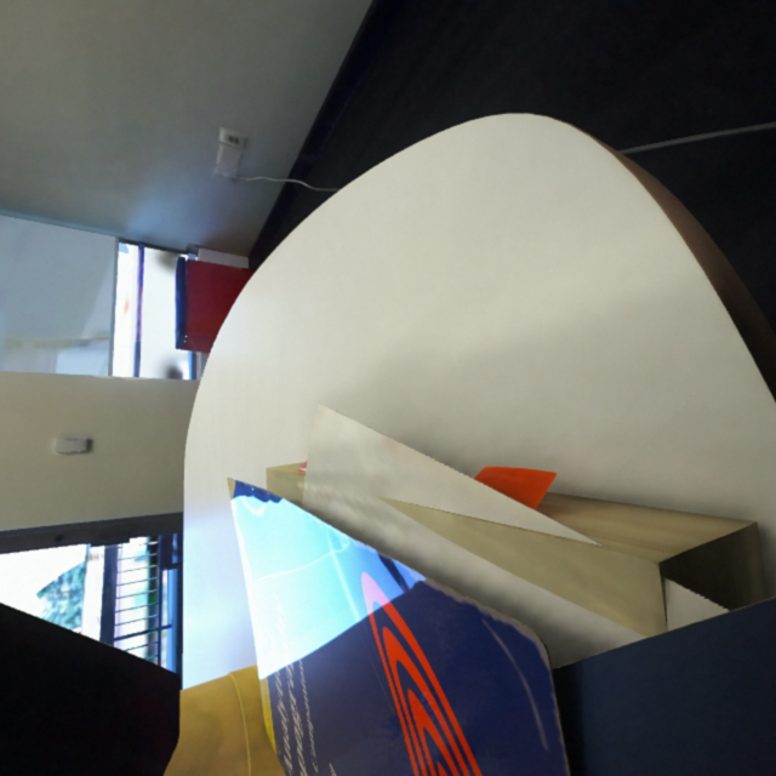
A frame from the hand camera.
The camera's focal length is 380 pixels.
**tool tip to the spot at x=348, y=232, distance please
Measure in cm. No need to be exact. Reply in plain English.**
The spot at x=348, y=232 sits 26cm from the gripper's fingertips.

**tool tip to the spot at x=741, y=471, distance please
Measure in cm. No need to be exact. Reply in plain English.**
The spot at x=741, y=471 sits 10cm from the gripper's fingertips.

